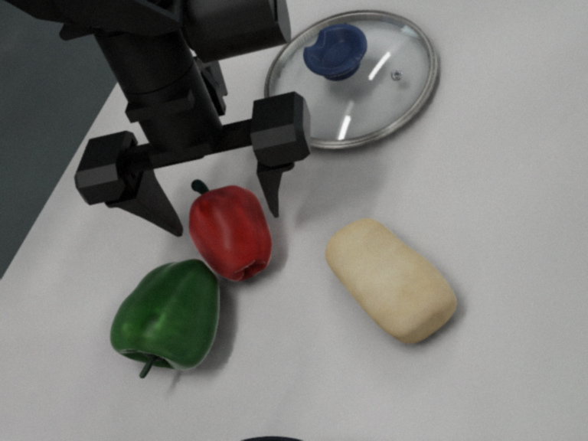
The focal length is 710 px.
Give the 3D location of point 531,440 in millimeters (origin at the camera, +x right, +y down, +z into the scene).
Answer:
(164, 152, 487)

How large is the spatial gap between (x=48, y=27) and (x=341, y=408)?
1909 mm

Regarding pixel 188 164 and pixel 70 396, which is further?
pixel 188 164

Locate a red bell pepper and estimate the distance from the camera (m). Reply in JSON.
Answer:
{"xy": [231, 215], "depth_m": 0.586}

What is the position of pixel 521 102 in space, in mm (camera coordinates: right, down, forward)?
(200, -104, 624)

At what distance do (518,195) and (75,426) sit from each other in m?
0.41

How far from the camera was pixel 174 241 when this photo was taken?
0.66m

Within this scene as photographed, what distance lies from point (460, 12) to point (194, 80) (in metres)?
0.32

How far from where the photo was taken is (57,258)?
2.257 ft

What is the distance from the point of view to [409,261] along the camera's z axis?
537 millimetres

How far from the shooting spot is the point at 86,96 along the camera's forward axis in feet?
6.32

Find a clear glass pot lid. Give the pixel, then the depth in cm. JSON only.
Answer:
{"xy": [352, 73], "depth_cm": 66.3}

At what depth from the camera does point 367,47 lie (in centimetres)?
64.9

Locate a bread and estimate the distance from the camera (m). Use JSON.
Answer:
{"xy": [400, 305], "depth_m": 0.520}

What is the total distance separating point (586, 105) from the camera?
23.79 inches

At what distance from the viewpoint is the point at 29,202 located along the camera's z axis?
70.50 inches

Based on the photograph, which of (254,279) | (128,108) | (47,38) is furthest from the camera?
(47,38)

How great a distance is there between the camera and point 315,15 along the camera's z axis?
0.75 m

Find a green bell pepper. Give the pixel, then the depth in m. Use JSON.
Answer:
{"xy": [151, 333], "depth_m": 0.544}

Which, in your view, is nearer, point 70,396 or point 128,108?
point 128,108

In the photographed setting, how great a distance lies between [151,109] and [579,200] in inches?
13.37
